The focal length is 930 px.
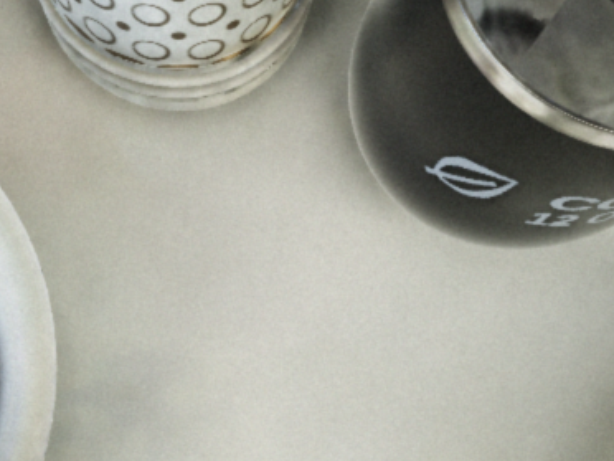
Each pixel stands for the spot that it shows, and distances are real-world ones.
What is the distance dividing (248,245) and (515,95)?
0.392 ft

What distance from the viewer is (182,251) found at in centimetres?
28.1

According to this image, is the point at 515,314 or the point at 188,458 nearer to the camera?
the point at 188,458

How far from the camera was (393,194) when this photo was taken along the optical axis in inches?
10.00

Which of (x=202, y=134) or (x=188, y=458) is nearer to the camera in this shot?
(x=188, y=458)

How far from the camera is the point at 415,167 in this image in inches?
9.14

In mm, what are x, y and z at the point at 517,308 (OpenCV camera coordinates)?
(63, 23, 291)

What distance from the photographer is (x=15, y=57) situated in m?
0.287

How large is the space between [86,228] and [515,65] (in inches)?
5.47

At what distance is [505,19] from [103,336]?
152 millimetres

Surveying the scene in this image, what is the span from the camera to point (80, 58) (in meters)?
0.275

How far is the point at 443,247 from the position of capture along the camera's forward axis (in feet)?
0.958

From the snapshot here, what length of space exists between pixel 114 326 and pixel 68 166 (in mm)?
52

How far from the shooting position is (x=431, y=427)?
0.280 metres

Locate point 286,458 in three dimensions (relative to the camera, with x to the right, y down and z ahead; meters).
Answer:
(-0.006, 0.066, 0.272)

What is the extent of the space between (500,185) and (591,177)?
0.021m

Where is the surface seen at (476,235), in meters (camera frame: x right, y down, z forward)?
(0.043, 0.001, 0.245)

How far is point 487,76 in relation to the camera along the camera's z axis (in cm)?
18.6

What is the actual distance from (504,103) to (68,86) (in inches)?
5.97

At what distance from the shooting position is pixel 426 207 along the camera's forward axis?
24.4 centimetres
